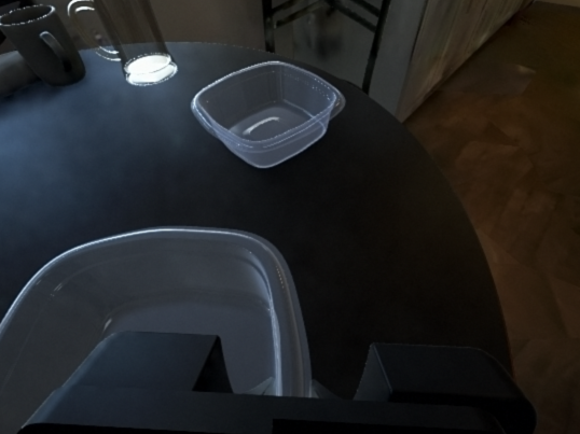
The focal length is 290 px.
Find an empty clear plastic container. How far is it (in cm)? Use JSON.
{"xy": [256, 114], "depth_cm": 45.5}
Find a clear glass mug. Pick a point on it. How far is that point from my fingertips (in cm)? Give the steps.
Where the fingertips would meet: at (291, 386), depth ≈ 14.5 cm
Clear glass mug: at (126, 33), depth ≈ 47.3 cm
Forward = object depth - fingertip depth = 47.3 - 14.5 = 32.8 cm
Right of the fingertips ≈ -26.2 cm
Down from the fingertips ≈ -38.3 cm
Total distance = sqrt(forward^2 + right^2 + down^2) = sqrt(32.8^2 + (-26.2)^2 + (-38.3)^2) = 56.8 cm
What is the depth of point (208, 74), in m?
0.55
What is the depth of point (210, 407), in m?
0.04
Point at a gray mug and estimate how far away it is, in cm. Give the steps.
Position in the image: (42, 24)
Opposite edges: (24, 60), (65, 29)
Size in pixels = sqrt((65 - 24)^2 + (60 - 29)^2) = 51 px
Real size ≈ 9.0 cm
Depth = focal length * real size / size in pixels = 290 * 9.0 / 51 = 51.2 cm
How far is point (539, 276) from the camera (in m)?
1.04
